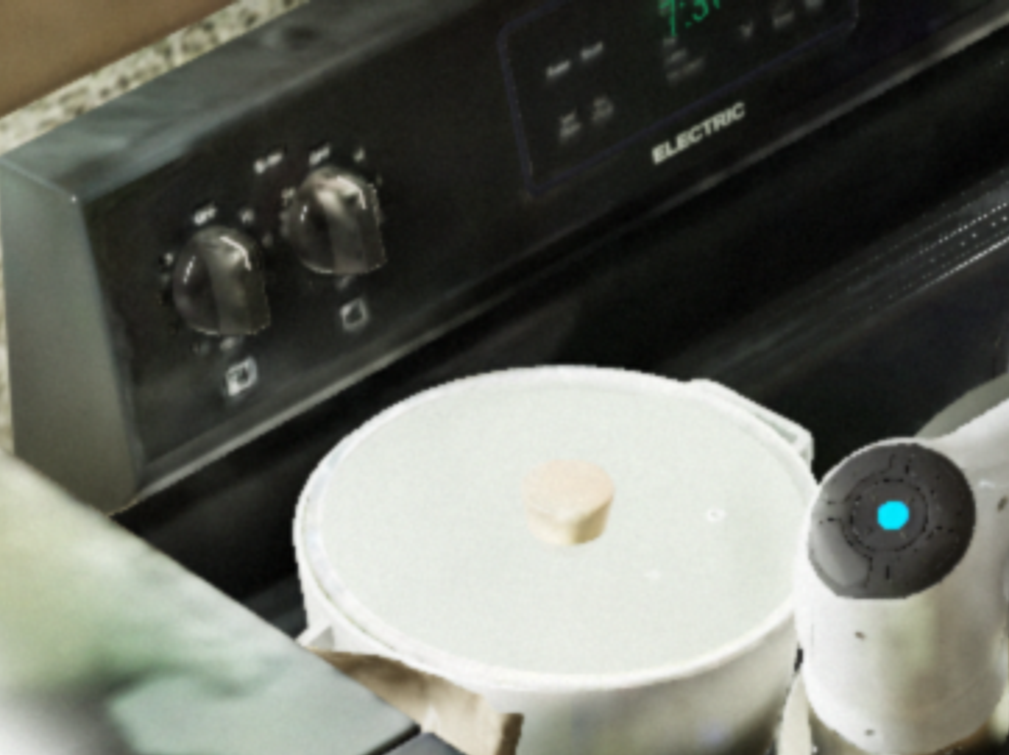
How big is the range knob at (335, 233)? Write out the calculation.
Actual size ~ 5.2 cm
Endpoints: (327, 167), (340, 275)
Size in pixels = sqrt((340 - 327)**2 + (275 - 167)**2) = 109 px
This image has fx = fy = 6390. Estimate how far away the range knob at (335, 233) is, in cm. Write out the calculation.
Depth = focal length * actual size / size in pixels = 6390 * 5.2 / 109 = 304.8 cm
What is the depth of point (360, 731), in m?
2.642
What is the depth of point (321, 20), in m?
3.053
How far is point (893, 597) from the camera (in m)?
2.589
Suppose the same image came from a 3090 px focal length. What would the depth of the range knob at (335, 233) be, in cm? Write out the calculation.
Depth = focal length * actual size / size in pixels = 3090 * 5.2 / 109 = 147.4 cm
